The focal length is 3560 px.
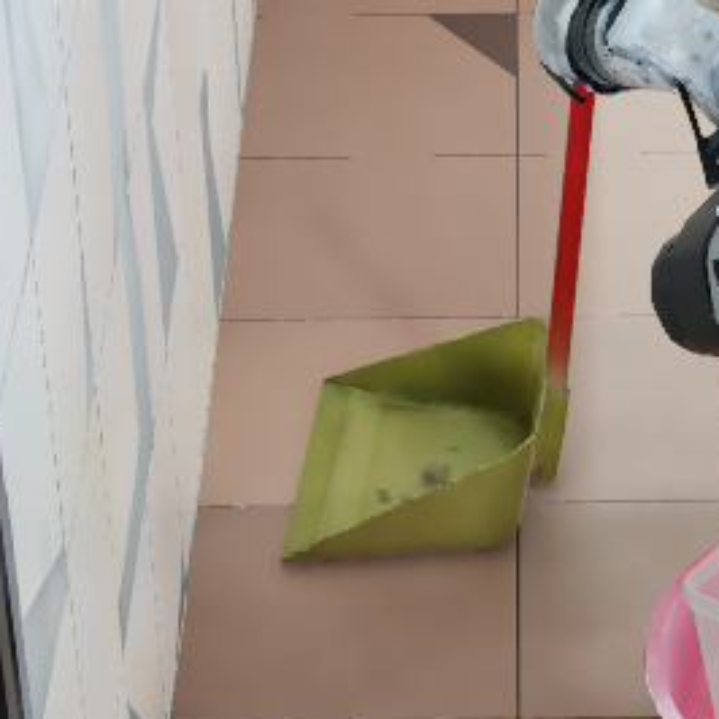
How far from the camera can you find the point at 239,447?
3322 millimetres

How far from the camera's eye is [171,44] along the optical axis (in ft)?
10.07

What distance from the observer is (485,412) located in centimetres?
334.6

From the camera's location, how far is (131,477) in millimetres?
2729

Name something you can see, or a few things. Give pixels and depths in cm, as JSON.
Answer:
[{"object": "olive dustpan", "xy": [406, 439], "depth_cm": 331.7}]

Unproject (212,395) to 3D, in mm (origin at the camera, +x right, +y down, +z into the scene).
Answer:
(-140, 35, 3391)

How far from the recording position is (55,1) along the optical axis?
7.666 feet

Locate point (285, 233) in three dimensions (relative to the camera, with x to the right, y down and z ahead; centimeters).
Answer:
(-7.5, -12.7, 361.9)

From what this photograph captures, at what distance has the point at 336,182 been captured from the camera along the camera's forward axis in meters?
3.70

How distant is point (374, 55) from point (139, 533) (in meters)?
1.24

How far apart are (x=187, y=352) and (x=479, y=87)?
0.78 meters

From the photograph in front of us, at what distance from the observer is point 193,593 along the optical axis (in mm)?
3146

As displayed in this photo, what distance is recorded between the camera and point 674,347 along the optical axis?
3.43 metres
